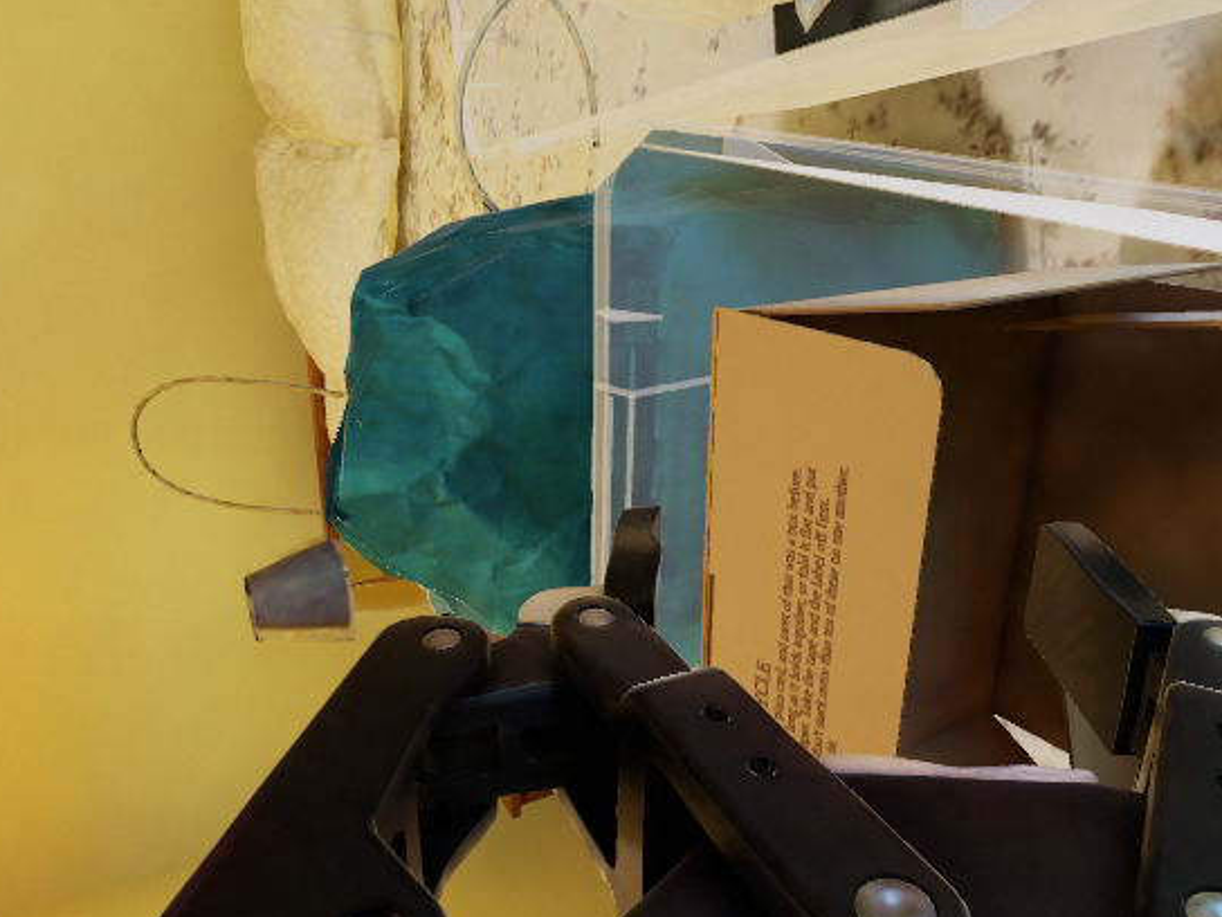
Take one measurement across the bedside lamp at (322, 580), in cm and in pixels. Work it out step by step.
Physical size ~ 21.2 cm
Opposite edges: (322, 541), (322, 642)
Size in the image = 642 - 541 = 101 px
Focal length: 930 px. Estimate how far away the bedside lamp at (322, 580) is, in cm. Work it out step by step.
Distance = focal length * physical size / size in the image = 930 * 21.2 / 101 = 195.2 cm
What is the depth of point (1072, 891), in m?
0.082
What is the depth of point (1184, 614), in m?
0.138
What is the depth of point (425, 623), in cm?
11.6
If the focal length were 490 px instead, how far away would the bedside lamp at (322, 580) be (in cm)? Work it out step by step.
Distance = focal length * physical size / size in the image = 490 * 21.2 / 101 = 102.9 cm
